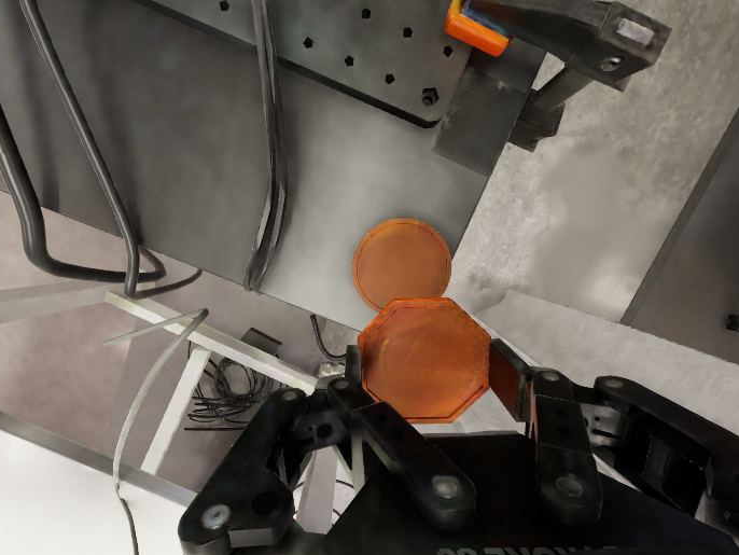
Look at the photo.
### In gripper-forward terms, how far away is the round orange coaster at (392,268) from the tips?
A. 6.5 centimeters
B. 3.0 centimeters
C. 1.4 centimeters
A

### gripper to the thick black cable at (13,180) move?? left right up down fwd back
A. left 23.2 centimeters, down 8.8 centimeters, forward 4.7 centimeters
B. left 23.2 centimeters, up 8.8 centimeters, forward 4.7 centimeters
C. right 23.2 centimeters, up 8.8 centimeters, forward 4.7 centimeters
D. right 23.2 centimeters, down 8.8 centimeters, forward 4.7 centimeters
B

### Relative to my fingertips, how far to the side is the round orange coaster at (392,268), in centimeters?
left 0.9 centimeters

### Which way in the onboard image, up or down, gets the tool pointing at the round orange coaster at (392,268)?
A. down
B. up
B

